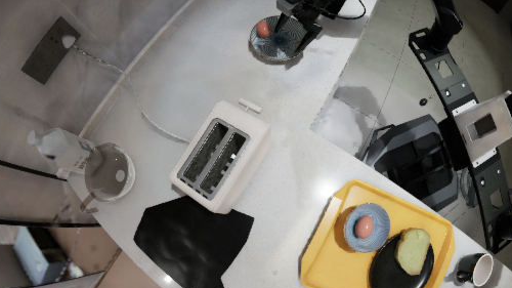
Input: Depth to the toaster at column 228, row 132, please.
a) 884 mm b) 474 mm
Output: b
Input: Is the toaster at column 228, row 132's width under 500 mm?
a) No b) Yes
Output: b
